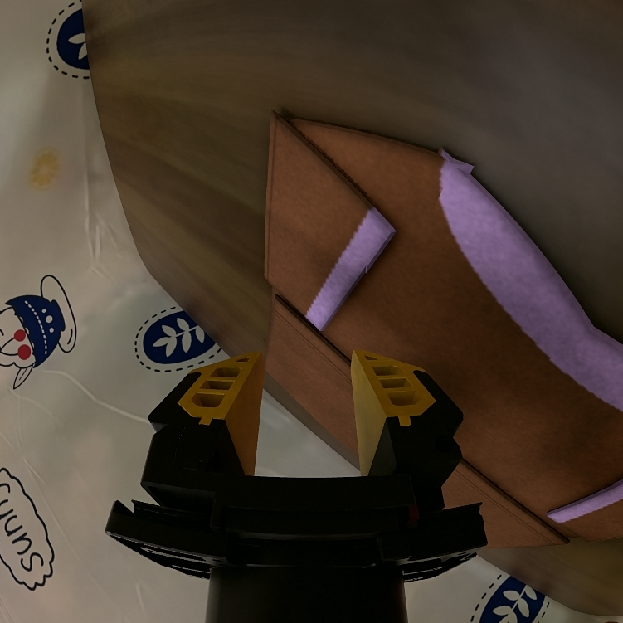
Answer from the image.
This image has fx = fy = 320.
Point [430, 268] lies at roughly 127 mm from the camera.
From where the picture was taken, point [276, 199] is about 164 mm away.
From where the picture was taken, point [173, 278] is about 433 mm away.
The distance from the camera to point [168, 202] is 294 mm.
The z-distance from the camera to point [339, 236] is 148 mm.
